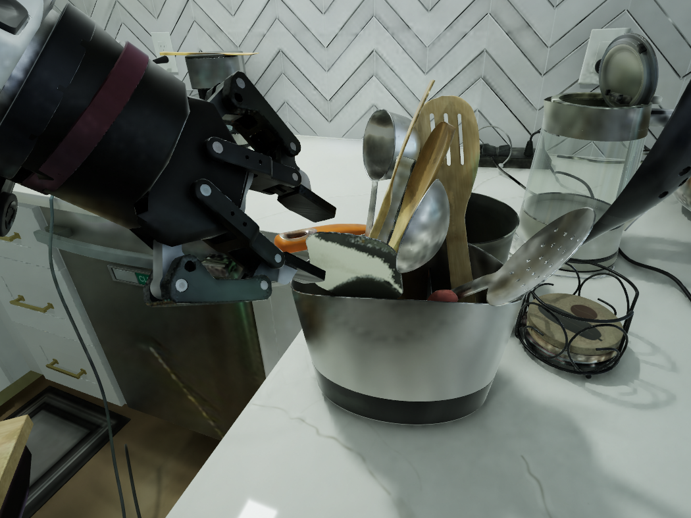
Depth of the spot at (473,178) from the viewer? 38.1 cm
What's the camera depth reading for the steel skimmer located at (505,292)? 27.1 cm
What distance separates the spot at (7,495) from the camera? 62.1 cm
